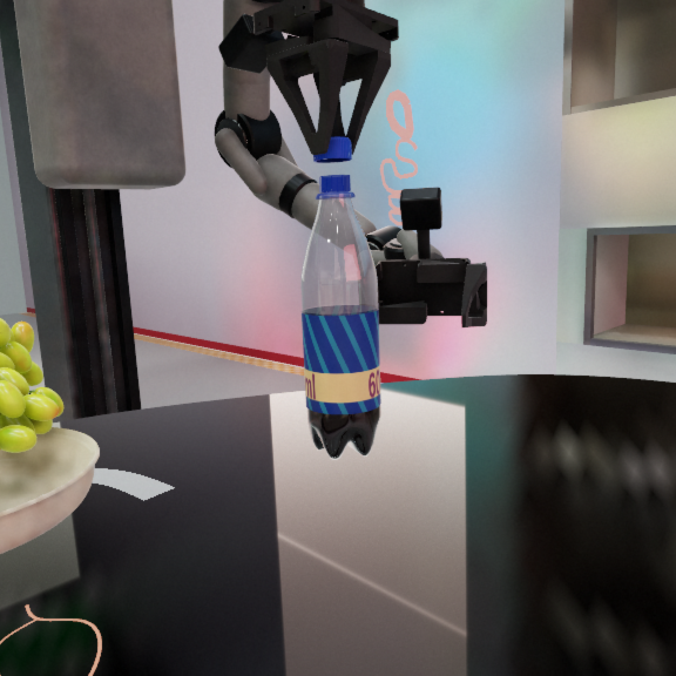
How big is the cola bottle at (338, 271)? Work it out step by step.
True size ≈ 22.0 cm
Endpoints: (335, 174), (344, 450)
Size in pixels = √((344 - 335)² + (450 - 174)²) = 276 px
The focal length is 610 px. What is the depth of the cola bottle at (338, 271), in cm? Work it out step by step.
Depth = focal length · true size / size in pixels = 610 · 22.0 / 276 = 48.6 cm
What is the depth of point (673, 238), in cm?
171.2
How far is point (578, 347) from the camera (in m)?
1.672
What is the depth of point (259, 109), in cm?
87.1
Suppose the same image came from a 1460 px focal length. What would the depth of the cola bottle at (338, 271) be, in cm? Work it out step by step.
Depth = focal length · true size / size in pixels = 1460 · 22.0 / 276 = 116.4 cm
